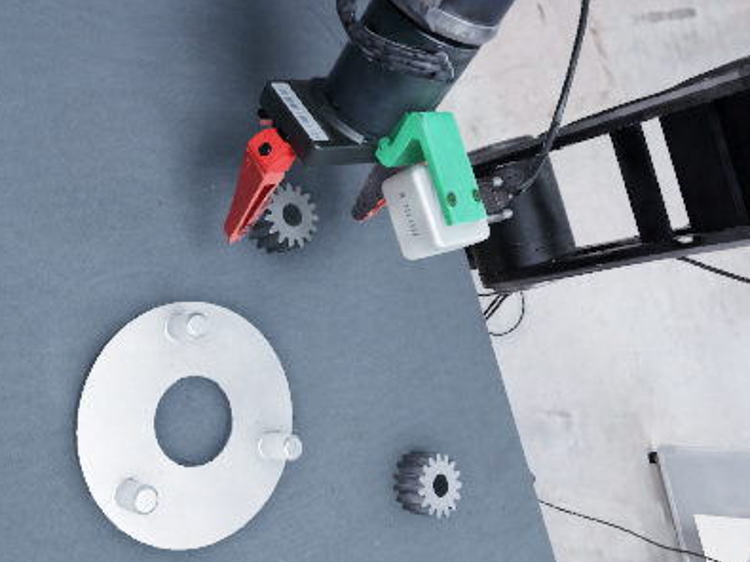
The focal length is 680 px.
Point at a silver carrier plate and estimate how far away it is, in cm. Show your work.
Position in the image: (243, 462)
Edges: (98, 509), (267, 341)
Span in the image = sqrt((267 - 98)^2 + (509 - 341)^2) = 238 px
Real span ≈ 13.7 cm
Depth = focal length * real span / span in the image = 680 * 13.7 / 238 = 39.1 cm
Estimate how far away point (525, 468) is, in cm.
55.9
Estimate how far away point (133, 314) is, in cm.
39.2
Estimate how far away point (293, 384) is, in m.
0.45
